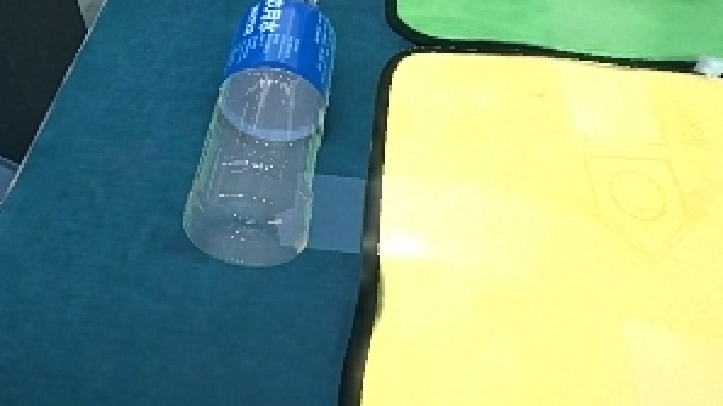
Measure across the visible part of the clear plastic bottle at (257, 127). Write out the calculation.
Actual size ≈ 6.0 cm
Opposite edges: (209, 121), (321, 137)
Size in the image = √((321 - 209)² + (137 - 121)²) = 113 px
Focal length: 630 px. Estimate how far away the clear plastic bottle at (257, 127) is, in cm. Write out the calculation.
Depth = focal length · actual size / size in the image = 630 · 6.0 / 113 = 33.5 cm
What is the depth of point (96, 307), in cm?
31.7
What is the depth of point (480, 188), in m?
0.359
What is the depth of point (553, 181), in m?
0.364
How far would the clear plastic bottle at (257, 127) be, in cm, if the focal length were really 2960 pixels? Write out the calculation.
Depth = focal length · actual size / size in the image = 2960 · 6.0 / 113 = 157.2 cm
